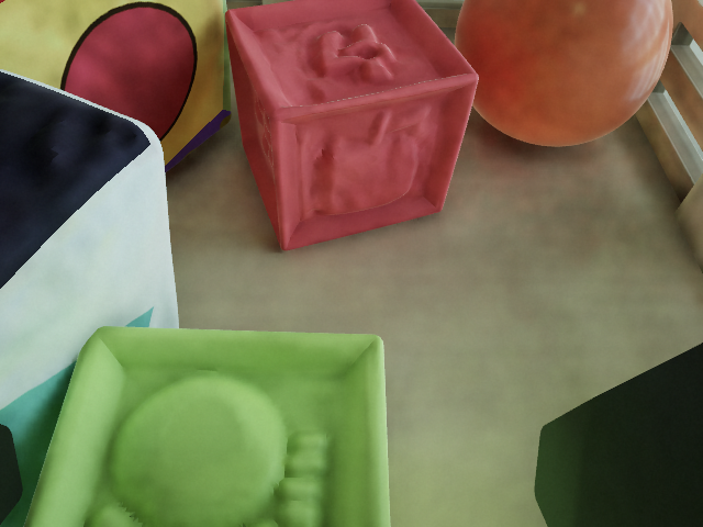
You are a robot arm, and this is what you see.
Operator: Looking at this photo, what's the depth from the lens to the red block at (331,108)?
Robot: around 149 millimeters
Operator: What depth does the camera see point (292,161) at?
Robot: around 161 millimeters
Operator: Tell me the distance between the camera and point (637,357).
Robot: around 169 millimeters
